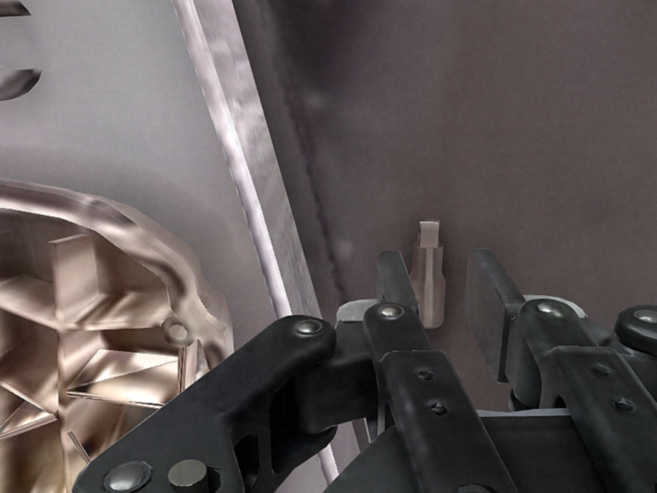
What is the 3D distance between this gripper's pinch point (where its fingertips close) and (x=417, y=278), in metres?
0.012

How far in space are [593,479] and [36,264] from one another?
0.184 m

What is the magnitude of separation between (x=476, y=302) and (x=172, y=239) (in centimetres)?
9.3

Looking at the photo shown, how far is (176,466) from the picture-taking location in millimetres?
83

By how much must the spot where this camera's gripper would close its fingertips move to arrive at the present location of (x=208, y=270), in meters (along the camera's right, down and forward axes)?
(-0.071, -0.002, 0.028)

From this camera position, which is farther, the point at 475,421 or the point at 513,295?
the point at 513,295

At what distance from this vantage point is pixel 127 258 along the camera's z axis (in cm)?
19.8

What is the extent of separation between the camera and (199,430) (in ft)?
0.300

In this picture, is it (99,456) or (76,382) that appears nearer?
(99,456)

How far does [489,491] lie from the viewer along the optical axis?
2.91 inches

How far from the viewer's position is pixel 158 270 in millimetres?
160

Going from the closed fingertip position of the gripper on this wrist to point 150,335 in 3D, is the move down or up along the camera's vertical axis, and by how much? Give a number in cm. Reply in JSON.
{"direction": "down", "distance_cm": 2.2}

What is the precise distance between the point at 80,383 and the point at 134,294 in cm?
3.3

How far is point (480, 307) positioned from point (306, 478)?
11.5 cm

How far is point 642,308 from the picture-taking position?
0.406 feet

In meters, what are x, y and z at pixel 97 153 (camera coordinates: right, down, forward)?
(-0.073, -0.030, 0.189)

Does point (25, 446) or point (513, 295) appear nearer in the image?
point (513, 295)

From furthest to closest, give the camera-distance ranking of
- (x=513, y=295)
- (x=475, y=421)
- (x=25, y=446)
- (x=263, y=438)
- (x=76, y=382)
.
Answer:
(x=25, y=446) → (x=76, y=382) → (x=513, y=295) → (x=263, y=438) → (x=475, y=421)

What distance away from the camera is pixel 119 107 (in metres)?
0.182

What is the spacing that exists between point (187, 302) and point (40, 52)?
89 millimetres

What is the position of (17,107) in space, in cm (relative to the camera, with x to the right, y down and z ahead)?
(-9.7, -4.4, 18.6)

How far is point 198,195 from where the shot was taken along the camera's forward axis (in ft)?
0.624

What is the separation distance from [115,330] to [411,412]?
151 mm

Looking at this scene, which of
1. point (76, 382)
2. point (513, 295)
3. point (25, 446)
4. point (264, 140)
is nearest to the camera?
point (513, 295)

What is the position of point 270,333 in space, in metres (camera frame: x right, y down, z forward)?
(-0.012, 0.017, 0.119)

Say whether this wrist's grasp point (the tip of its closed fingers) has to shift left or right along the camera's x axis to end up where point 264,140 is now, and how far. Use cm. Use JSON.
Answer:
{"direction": "left", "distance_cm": 4.8}

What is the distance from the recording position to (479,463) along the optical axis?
0.255ft
